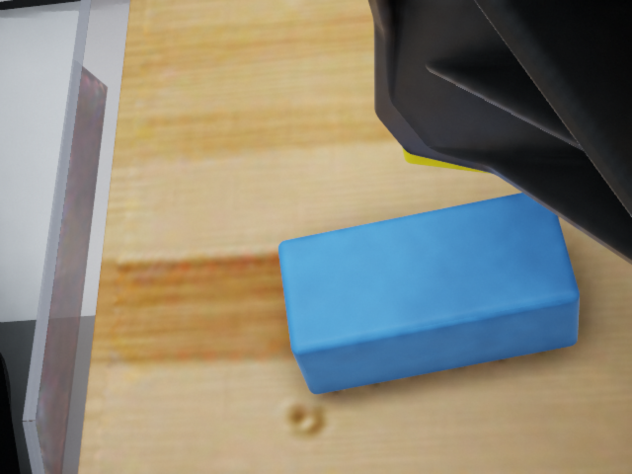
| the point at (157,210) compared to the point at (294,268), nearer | the point at (294,268) |
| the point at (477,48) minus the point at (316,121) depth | -15 cm |
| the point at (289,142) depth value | 32 cm |
